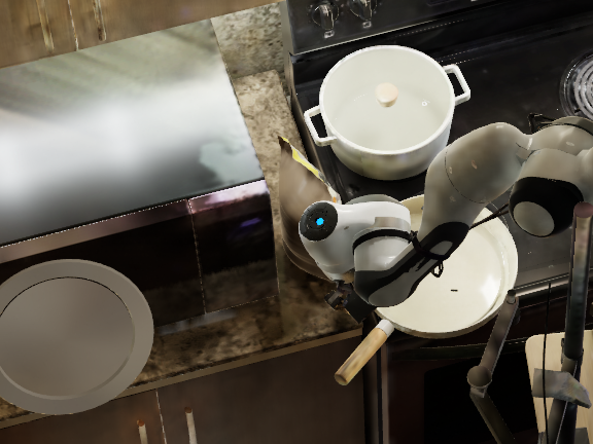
Subtracting the depth of the dark grey bent sheet at x=573, y=393 from that of the stove knob at x=325, y=7 gives 0.87 m.
The pot lid at x=373, y=119 lies at roughly 4.48 m from the camera.
The camera sees the white pot at x=406, y=161 at a depth of 4.47 m.
In terms of distance to the camera, between point x=124, y=354 and point x=562, y=96 the larger belongs to point x=562, y=96.
The real-world distance between the white pot at x=406, y=161 and the stove knob at x=325, y=7 is approximately 0.32 m.
The estimated depth of point x=528, y=294 from the camera is 4.39 m.
